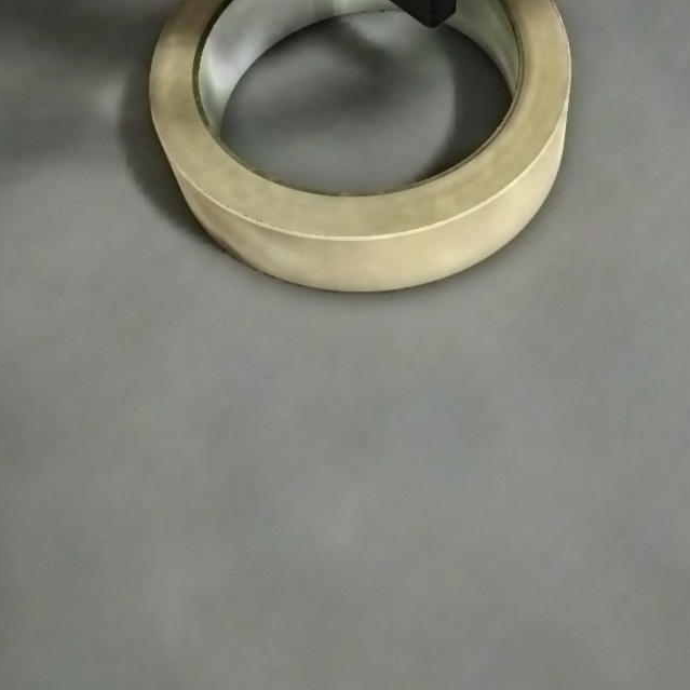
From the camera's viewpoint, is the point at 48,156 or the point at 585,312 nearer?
the point at 585,312

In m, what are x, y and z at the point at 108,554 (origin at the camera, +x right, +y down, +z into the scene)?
(-0.050, 0.045, 0.229)

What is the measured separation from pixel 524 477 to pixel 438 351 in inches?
1.39

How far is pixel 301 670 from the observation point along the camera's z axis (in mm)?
214

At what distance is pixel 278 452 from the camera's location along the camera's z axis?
0.769ft

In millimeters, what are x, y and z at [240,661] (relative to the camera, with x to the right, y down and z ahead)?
(-21, 64, 216)

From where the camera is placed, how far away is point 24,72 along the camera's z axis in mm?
291

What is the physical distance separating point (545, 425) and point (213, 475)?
74 millimetres

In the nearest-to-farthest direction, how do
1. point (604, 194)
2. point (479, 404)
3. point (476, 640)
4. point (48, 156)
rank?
point (476, 640)
point (479, 404)
point (604, 194)
point (48, 156)

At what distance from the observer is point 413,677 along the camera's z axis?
0.692ft

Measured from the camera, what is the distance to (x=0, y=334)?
25.5 cm

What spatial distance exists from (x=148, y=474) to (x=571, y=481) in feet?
0.304

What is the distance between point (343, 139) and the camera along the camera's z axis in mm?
270

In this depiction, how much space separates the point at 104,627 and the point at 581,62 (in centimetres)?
18.2

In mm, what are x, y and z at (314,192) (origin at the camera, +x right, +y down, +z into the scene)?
(-7, -34, 234)

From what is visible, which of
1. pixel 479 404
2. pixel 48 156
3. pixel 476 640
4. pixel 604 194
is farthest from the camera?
pixel 48 156

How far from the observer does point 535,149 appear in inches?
9.17

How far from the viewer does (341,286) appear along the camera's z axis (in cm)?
24.7

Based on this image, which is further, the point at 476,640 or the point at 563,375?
the point at 563,375

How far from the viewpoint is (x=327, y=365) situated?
242 millimetres

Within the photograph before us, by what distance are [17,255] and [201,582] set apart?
0.098 metres

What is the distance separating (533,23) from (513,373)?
0.085 m

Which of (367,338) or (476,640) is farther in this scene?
(367,338)
